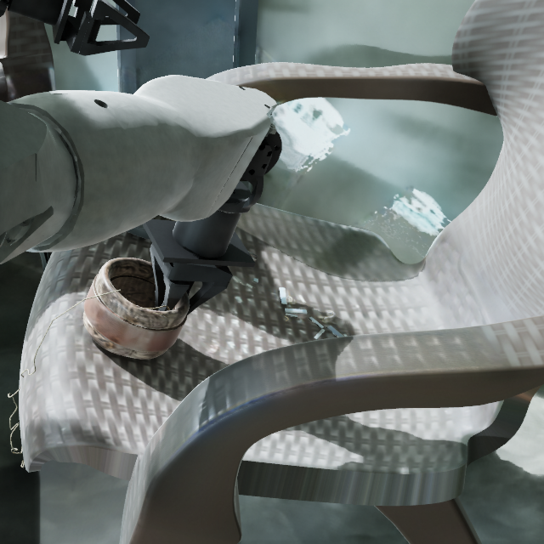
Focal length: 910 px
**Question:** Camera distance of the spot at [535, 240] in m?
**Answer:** 0.978

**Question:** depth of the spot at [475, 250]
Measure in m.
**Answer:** 1.079

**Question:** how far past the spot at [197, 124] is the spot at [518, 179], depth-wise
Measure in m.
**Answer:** 0.356

